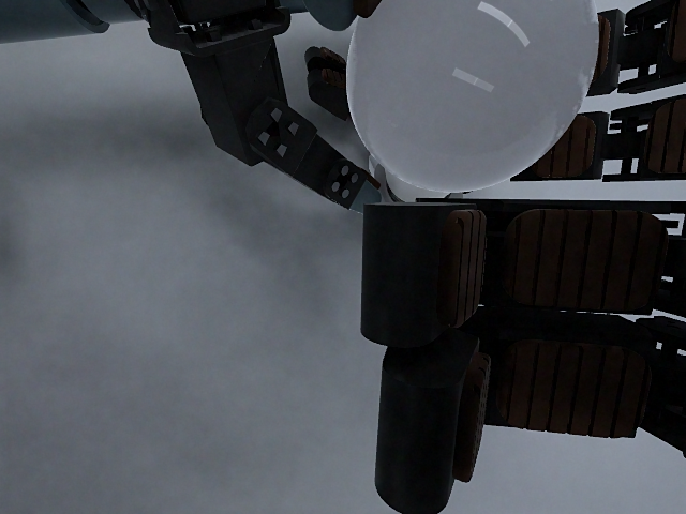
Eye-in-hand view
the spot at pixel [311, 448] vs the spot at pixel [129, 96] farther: the spot at pixel [129, 96]
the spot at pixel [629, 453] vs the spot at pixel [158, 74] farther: the spot at pixel [158, 74]
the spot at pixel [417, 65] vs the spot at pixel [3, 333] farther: the spot at pixel [3, 333]
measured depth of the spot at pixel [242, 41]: 0.090 m
